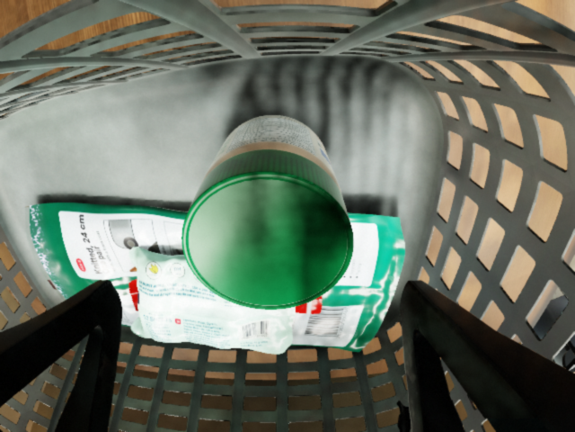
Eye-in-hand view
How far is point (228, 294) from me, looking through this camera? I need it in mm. 119 mm
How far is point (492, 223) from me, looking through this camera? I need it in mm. 235 mm
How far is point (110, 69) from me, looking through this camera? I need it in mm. 85 mm
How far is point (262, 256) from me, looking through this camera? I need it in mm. 108 mm
